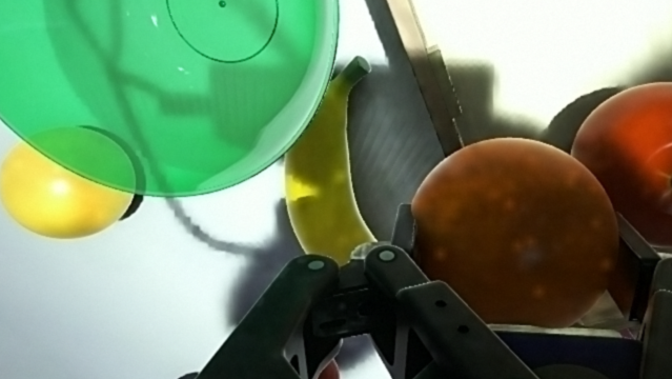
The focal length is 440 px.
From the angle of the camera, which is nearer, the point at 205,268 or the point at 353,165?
the point at 353,165

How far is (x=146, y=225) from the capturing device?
30.6 cm

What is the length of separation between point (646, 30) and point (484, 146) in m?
0.137

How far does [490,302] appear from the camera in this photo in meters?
0.124

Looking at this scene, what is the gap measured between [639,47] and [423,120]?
0.116 meters

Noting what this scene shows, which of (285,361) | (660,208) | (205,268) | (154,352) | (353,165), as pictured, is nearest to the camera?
(285,361)

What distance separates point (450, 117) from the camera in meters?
0.189

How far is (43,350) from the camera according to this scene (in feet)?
1.190

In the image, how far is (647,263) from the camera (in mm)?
113

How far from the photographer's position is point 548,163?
0.127 meters

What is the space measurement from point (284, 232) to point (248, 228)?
0.023 m

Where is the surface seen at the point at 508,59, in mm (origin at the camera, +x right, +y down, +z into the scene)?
(90, -68, 219)

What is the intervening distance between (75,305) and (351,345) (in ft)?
0.636

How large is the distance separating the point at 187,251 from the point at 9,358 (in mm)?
179

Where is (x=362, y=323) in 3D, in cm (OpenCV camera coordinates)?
(0.8, 3.6, 12.0)

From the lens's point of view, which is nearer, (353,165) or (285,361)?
(285,361)

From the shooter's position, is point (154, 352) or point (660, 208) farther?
point (154, 352)

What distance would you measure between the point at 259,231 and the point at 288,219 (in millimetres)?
21

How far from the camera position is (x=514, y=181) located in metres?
0.123

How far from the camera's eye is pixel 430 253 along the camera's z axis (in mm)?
135

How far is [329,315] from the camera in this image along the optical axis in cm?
11.7

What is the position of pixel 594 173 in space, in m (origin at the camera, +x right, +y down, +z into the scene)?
(0.110, -0.007, 0.174)

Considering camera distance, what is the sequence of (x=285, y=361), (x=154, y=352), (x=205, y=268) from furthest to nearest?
(x=154, y=352) → (x=205, y=268) → (x=285, y=361)
